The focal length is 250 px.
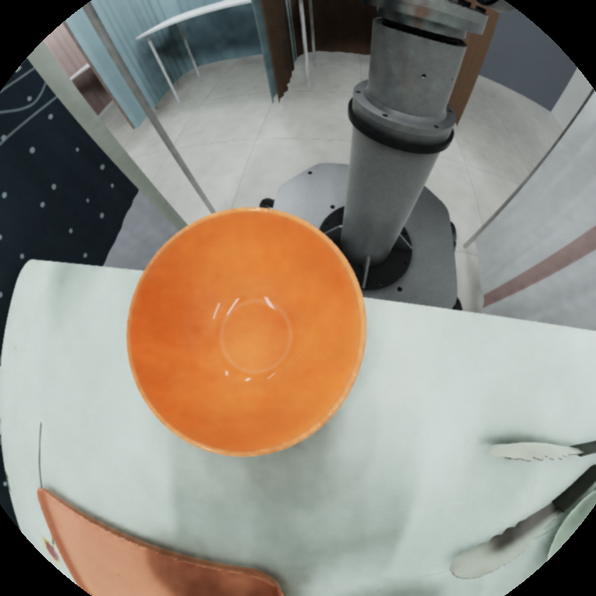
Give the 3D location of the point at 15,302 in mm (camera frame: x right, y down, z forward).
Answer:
(-404, 6, 190)

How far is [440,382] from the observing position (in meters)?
0.131

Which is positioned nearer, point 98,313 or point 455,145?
point 98,313

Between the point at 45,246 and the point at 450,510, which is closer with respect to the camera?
the point at 450,510

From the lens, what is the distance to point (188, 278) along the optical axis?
136 mm

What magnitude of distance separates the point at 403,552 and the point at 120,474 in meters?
0.221

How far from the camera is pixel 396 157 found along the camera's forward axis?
0.258 meters

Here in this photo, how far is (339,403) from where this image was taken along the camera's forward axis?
0.088 meters

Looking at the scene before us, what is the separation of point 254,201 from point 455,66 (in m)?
1.019

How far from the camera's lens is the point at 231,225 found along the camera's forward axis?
0.125m

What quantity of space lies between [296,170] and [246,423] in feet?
3.931

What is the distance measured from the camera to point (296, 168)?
43.43 inches

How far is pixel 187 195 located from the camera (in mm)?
1125

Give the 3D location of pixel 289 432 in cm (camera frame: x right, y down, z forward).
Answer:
(-0.4, 5.6, 9.4)

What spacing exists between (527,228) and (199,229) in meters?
0.819

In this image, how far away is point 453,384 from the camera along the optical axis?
130 millimetres

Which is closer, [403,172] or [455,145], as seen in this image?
[403,172]

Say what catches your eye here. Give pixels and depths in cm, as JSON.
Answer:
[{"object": "orange bowl", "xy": [263, 324], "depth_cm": 14.9}]
